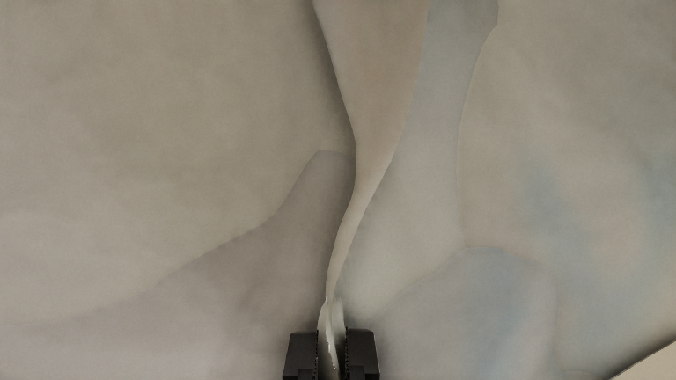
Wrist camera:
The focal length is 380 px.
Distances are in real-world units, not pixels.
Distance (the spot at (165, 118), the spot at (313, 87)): 2 in
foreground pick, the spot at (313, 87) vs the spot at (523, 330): the spot at (523, 330)
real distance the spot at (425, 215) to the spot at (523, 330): 2 in
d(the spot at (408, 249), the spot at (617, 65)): 4 in
